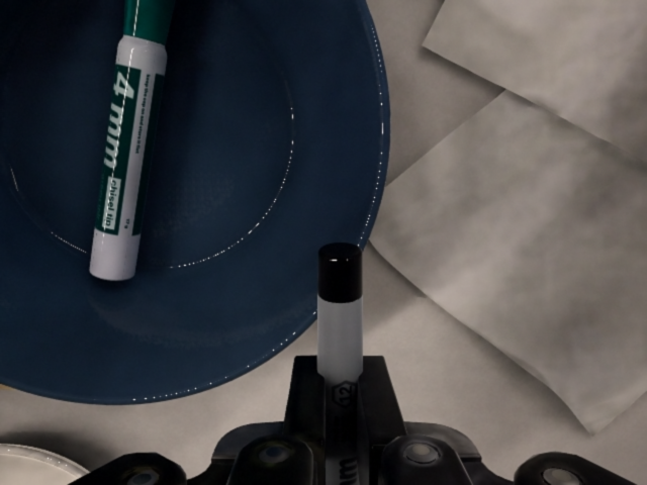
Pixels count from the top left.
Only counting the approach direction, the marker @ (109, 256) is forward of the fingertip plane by 0.081m.
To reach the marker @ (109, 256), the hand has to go left.
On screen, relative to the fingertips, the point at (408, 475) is lower.
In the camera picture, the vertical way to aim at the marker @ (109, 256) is up.
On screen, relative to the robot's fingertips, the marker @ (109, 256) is higher.
